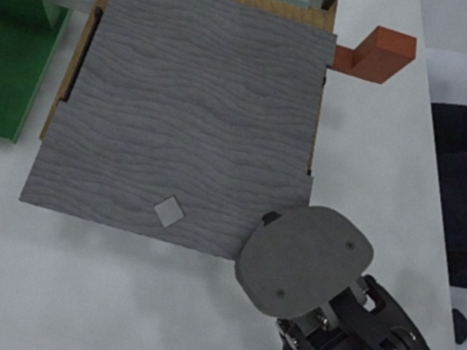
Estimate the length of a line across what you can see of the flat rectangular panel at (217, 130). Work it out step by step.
Physical size ≈ 12.8 cm
Endpoints: (75, 83), (308, 160)
Apparent size = sqrt((308 - 75)^2 + (160 - 83)^2) = 245 px
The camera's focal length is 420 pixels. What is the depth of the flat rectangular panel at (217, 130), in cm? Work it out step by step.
Depth = focal length * physical size / apparent size = 420 * 12.8 / 245 = 21.9 cm
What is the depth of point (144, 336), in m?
0.272
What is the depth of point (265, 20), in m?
0.245
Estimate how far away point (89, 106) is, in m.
0.211
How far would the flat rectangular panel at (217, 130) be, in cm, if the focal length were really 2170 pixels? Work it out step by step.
Depth = focal length * physical size / apparent size = 2170 * 12.8 / 245 = 113.4 cm
